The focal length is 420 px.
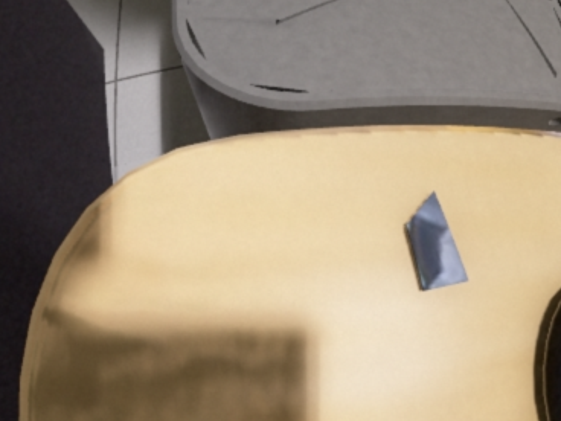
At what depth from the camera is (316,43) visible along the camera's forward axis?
154 mm

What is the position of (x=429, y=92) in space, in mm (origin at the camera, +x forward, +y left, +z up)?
(148, -55, 46)

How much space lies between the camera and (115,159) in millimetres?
394

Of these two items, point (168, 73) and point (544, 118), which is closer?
point (544, 118)

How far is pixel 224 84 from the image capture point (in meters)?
0.147

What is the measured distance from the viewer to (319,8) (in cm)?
15.9

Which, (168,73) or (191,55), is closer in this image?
(191,55)

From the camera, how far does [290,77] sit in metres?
0.149

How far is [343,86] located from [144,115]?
31.0 cm

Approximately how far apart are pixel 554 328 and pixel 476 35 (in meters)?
0.129

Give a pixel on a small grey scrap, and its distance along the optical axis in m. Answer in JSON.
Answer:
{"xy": [429, 258], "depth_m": 0.091}

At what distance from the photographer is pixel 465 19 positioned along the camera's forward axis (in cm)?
16.0

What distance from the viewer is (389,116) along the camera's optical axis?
0.157m

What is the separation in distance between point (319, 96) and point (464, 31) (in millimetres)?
75

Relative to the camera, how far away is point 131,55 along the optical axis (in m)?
0.428

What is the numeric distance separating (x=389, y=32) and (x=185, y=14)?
8.1 centimetres

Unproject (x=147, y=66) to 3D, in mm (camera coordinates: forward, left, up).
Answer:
(423, 142, 161)

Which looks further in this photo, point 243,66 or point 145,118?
point 145,118
